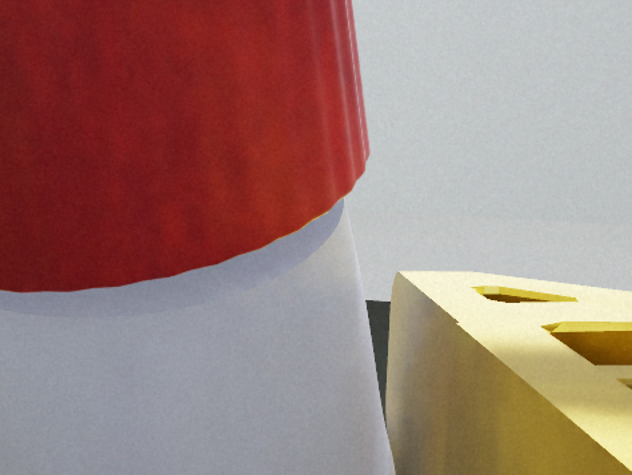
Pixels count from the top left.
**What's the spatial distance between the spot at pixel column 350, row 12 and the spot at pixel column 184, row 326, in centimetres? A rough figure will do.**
2 cm

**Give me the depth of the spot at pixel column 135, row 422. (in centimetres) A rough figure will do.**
6 cm

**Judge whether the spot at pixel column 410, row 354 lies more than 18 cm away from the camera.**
no

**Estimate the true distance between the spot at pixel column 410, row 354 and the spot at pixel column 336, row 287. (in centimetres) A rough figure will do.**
1 cm

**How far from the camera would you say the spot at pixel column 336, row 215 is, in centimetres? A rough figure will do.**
7 cm

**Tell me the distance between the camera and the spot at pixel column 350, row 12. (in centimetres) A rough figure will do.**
6 cm

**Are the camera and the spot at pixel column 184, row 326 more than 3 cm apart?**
yes

